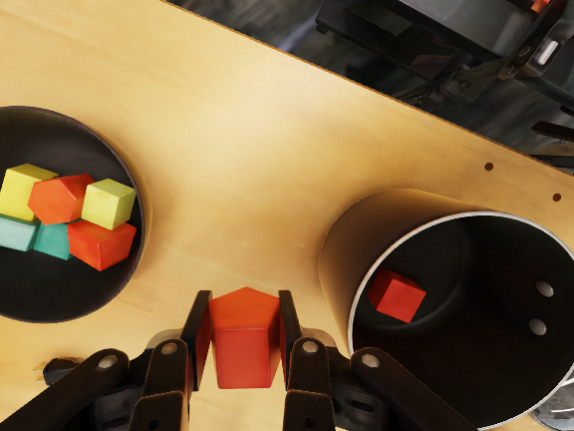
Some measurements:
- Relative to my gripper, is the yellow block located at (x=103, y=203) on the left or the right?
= left
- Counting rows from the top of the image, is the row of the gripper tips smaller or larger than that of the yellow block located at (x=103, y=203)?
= larger
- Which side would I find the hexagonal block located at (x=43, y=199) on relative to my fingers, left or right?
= left
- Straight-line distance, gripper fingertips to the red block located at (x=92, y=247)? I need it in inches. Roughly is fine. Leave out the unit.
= 6
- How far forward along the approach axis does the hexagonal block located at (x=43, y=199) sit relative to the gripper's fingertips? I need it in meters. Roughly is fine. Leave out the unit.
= 0.09
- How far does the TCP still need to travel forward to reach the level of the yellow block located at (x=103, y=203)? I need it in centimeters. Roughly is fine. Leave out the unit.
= 10
